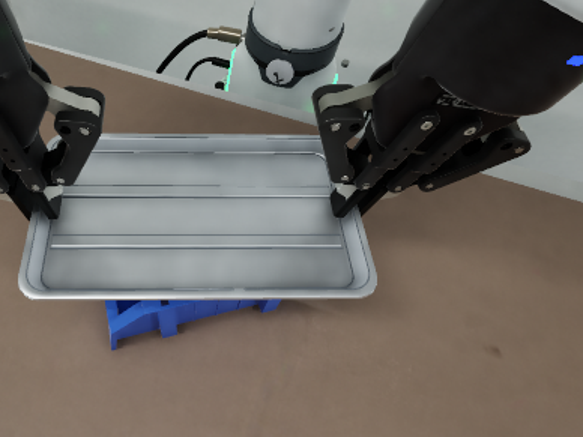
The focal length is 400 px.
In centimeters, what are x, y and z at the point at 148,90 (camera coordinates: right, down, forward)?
(-18.2, -15.7, 46.8)

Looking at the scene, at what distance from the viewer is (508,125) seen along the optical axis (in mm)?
265

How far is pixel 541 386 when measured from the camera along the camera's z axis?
38.8 cm

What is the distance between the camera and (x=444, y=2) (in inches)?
7.63

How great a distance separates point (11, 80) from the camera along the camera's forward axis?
0.512 feet

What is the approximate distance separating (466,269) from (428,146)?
21.6cm

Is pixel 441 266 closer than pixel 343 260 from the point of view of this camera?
No

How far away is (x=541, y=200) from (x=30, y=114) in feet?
1.654

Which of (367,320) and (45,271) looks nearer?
(45,271)

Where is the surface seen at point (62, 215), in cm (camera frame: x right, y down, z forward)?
(-16.9, -0.3, 25.7)

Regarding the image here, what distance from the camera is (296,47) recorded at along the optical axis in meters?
0.495

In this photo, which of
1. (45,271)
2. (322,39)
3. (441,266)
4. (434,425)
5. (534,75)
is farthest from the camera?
(322,39)

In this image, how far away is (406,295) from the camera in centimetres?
40.3

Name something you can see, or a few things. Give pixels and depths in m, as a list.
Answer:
- silver metal tray (233, 224): 0.291 m

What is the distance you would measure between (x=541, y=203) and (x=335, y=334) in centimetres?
28.0

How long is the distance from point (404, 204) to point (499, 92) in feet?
0.886

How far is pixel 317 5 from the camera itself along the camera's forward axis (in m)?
0.456

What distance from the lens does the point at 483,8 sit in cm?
18.0
